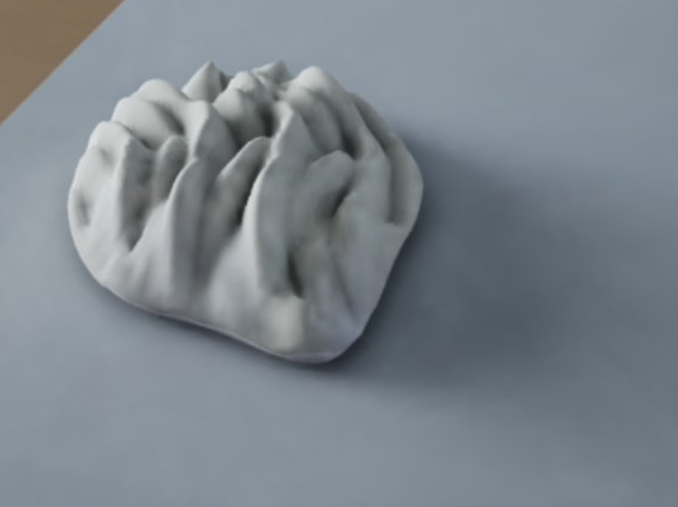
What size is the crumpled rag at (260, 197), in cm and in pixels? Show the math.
Real size ≈ 13.3 cm
Edge pixels: (90, 139), (400, 246)
Apparent size = √((400 - 90)² + (246 - 139)²) = 328 px
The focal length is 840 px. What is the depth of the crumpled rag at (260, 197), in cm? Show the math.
Distance = focal length · real size / apparent size = 840 · 13.3 / 328 = 34.1 cm
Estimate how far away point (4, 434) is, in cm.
28.7
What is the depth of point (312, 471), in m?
0.271
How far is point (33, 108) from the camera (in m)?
0.427
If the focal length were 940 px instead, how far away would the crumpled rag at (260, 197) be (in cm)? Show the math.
Distance = focal length · real size / apparent size = 940 · 13.3 / 328 = 38.1 cm
